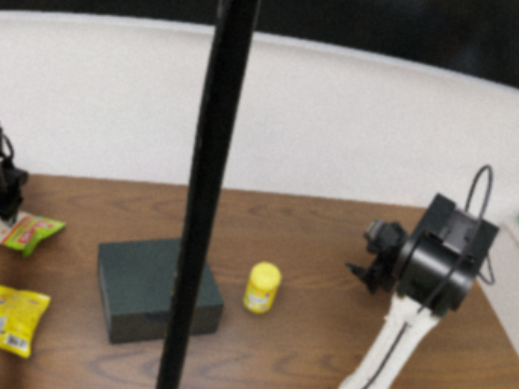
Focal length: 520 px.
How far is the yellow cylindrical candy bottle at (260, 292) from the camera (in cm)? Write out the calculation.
Actual size ≈ 10.2 cm
Edges: (254, 311), (270, 263)
Size in the image = √((270 − 254)² + (311 − 263)²) = 51 px
Depth = focal length × actual size / size in the image = 520 × 10.2 / 51 = 104.0 cm
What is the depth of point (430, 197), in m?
1.480
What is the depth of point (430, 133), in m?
1.336
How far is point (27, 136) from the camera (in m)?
1.272
